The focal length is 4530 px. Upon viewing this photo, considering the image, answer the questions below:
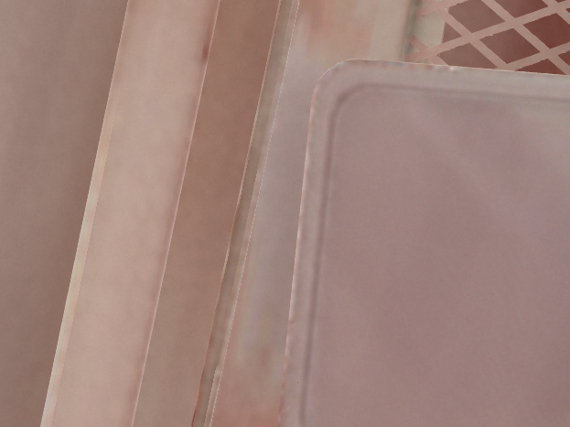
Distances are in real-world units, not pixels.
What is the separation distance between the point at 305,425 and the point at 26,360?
0.084m

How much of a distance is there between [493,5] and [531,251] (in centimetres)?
12.8

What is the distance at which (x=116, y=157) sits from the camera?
976 mm

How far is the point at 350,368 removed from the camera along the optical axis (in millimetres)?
1055

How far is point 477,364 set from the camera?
41.15 inches

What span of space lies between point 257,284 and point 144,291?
11.7 centimetres

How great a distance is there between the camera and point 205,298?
1209 millimetres

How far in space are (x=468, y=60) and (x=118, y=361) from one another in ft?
1.324

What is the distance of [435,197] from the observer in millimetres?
1051

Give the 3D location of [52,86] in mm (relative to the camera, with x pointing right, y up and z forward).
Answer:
(-55, 30, 1071)

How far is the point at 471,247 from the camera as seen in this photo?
1047 mm

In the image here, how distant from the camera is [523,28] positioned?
3.776 feet

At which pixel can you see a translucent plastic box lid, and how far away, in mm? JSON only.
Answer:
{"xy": [453, 196], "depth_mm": 1050}

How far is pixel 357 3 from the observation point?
44.12 inches

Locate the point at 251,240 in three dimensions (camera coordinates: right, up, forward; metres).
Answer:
(-0.008, -0.007, 1.081)
